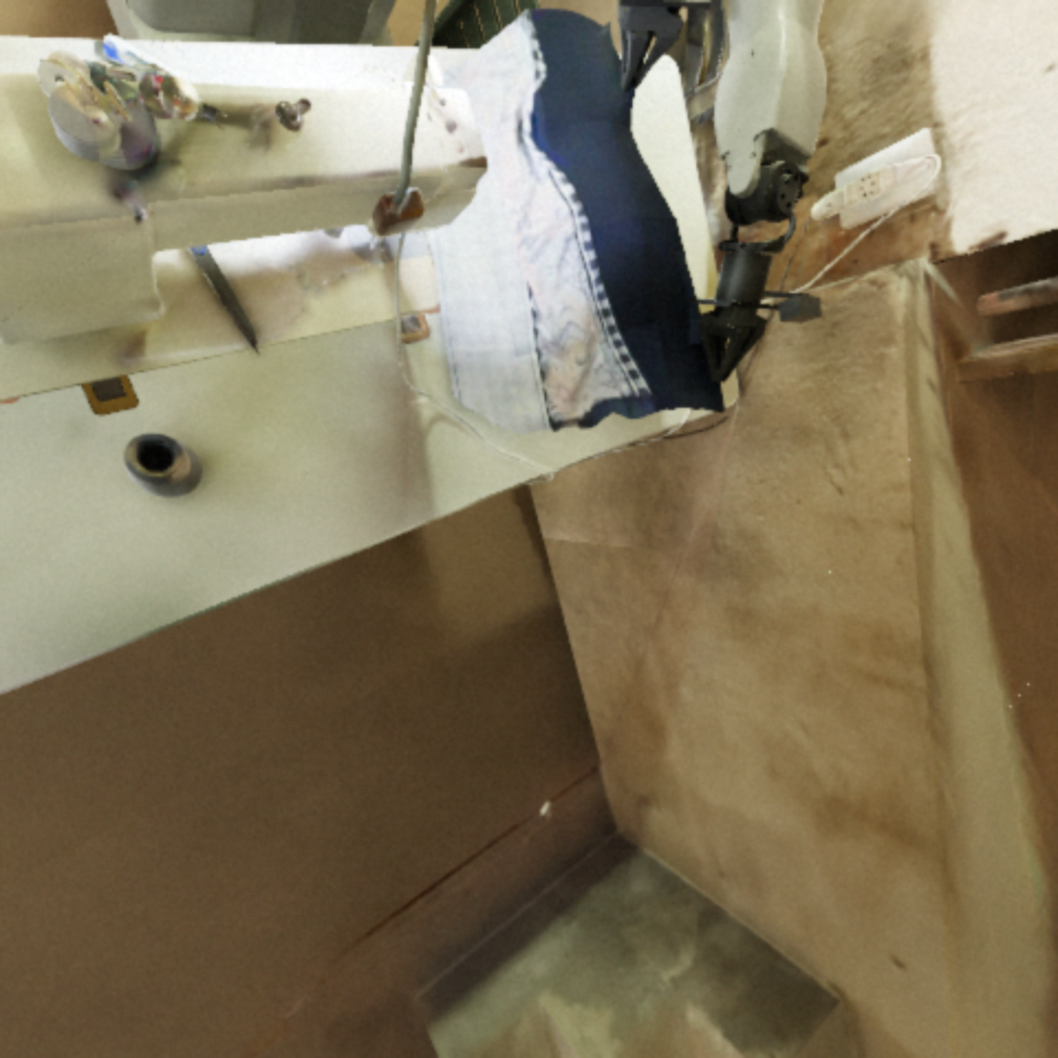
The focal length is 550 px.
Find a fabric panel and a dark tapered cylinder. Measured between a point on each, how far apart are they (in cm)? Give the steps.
Fabric panel: pixel (514, 320), depth ≈ 73.0 cm
Dark tapered cylinder: pixel (170, 474), depth ≈ 46.5 cm
Gap in the image plane ≈ 38.0 cm
Depth gap = 73.0 − 46.5 = 26.5 cm
Distance = √(gap in the image plane² + depth gap²) = √(38.0² + 26.5²) = 46.3 cm
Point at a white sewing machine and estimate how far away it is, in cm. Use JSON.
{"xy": [27, 166], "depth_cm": 33.5}
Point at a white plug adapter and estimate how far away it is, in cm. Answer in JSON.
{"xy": [871, 181], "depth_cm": 74.7}
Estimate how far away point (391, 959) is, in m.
1.58
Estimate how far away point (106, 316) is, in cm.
51.6
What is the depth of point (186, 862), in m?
1.31
